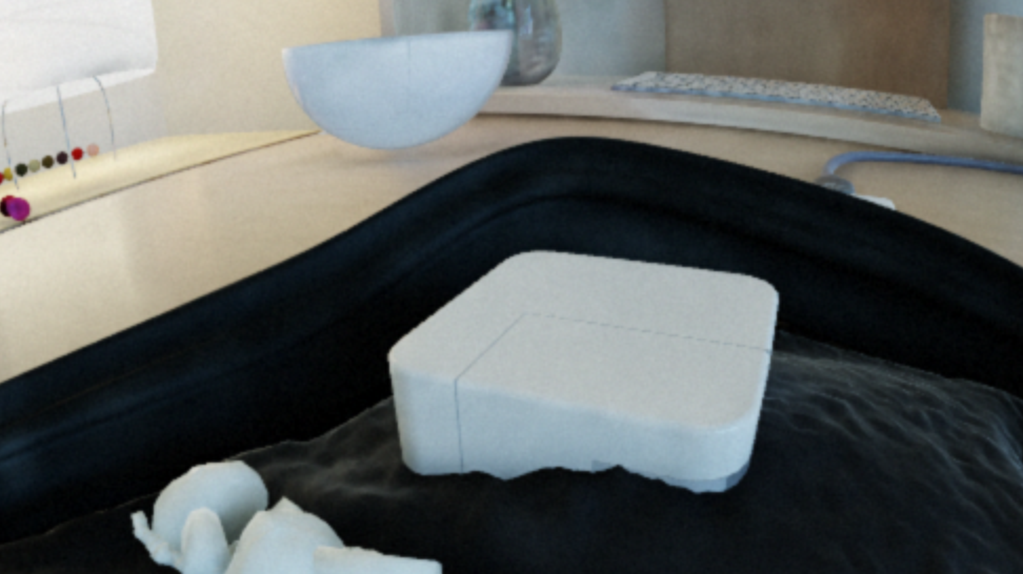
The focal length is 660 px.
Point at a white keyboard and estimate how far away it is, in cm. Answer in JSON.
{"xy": [733, 85], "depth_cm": 49.9}
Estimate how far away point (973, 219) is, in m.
0.227
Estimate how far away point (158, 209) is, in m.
0.328
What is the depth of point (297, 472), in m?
0.090
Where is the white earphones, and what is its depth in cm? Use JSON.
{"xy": [276, 556], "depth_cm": 5.9}
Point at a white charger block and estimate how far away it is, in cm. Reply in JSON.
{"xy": [487, 371], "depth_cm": 7.3}
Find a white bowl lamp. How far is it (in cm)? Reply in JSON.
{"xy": [388, 72], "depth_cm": 34.6}
